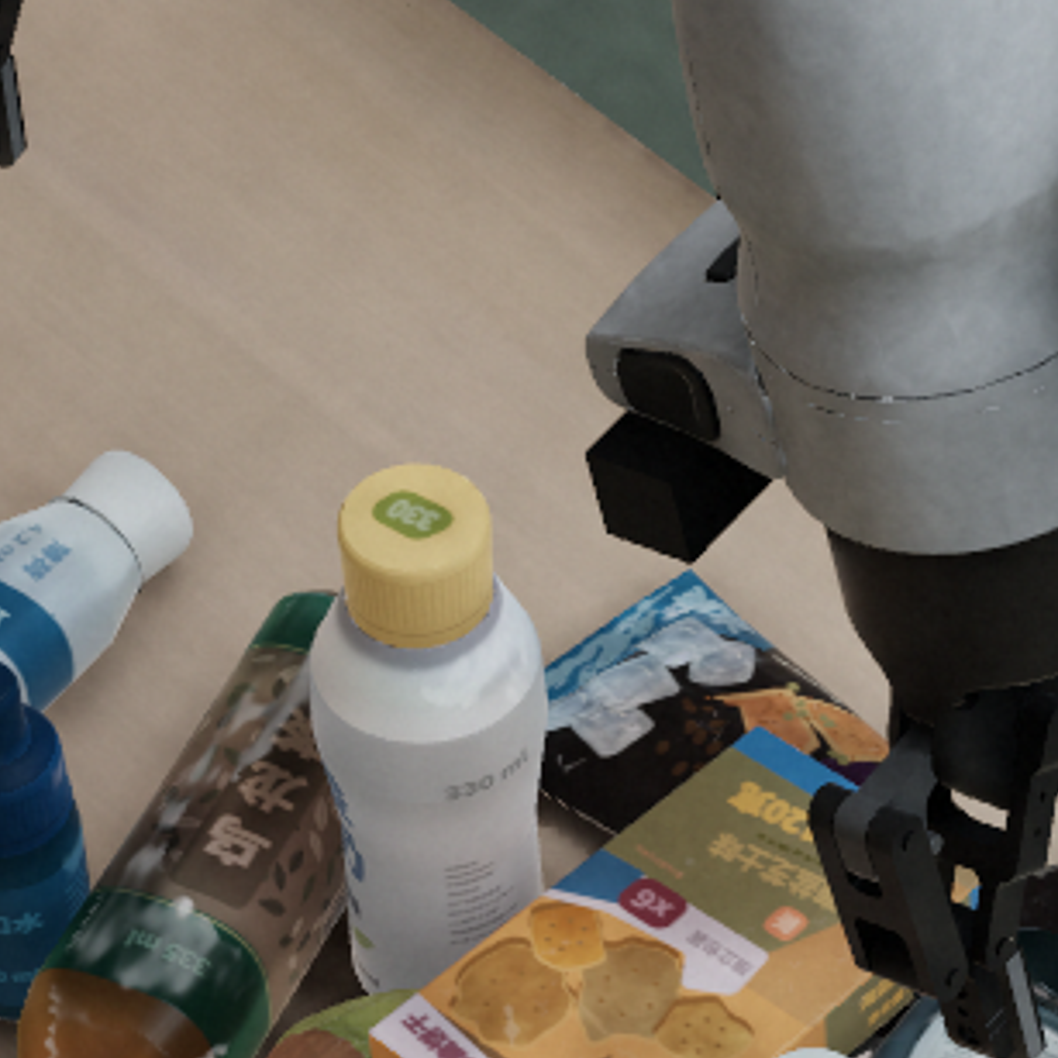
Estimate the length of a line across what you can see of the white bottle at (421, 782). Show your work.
Physical size ~ 6.0 cm
Endpoints: (330, 794), (540, 767)
Apparent size = sqrt((540 - 330)**2 + (794 - 767)**2) = 212 px
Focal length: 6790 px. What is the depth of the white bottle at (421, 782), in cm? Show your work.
Distance from the camera = focal length * physical size / apparent size = 6790 * 6.0 / 212 = 192.2 cm
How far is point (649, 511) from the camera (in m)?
1.54
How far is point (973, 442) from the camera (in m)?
1.46
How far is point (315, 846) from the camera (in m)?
1.97
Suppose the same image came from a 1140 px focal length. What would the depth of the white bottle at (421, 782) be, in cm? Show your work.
Distance from the camera = focal length * physical size / apparent size = 1140 * 6.0 / 212 = 32.3 cm
